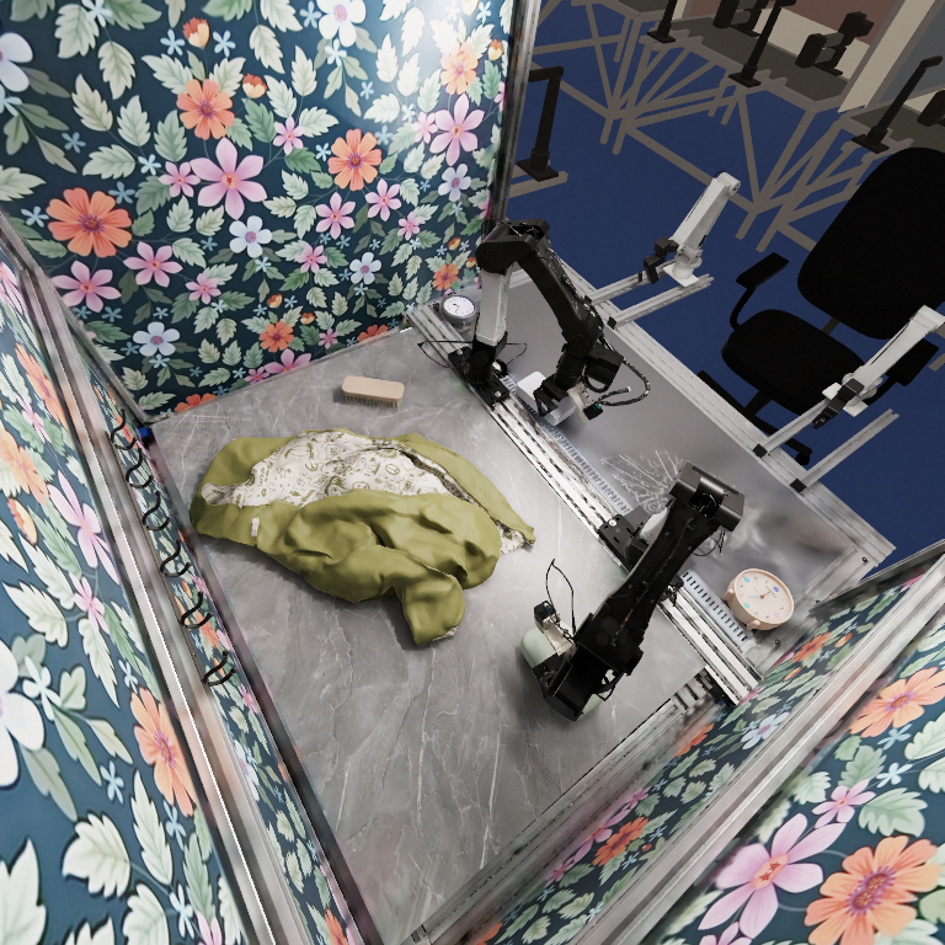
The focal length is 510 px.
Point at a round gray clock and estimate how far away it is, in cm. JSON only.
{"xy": [454, 303], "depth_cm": 145.2}
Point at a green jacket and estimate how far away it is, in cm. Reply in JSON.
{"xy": [437, 539], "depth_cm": 100.4}
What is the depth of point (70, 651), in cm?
37.7
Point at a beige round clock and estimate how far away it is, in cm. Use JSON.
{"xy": [758, 603], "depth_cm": 103.6}
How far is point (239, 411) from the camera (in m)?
1.219
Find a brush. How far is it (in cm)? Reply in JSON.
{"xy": [353, 389], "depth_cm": 124.0}
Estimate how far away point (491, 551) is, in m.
1.026
